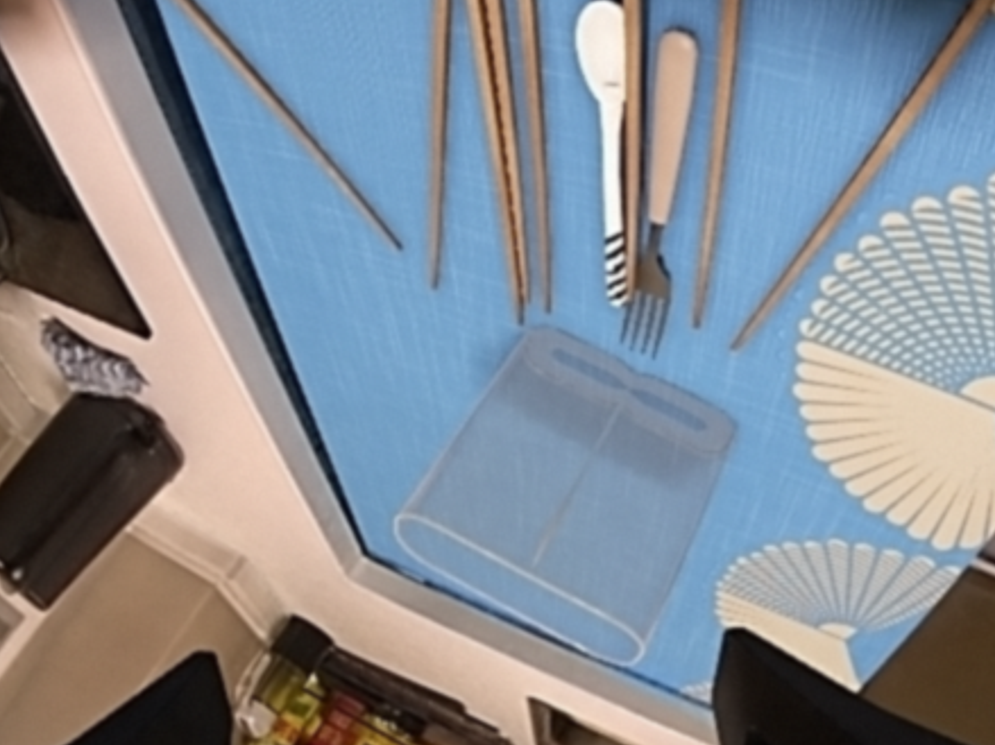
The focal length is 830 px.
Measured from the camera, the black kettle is 31 inches away.
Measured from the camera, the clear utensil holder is 17 inches away.
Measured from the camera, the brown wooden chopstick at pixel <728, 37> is 11 inches away.
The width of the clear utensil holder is 5 inches.
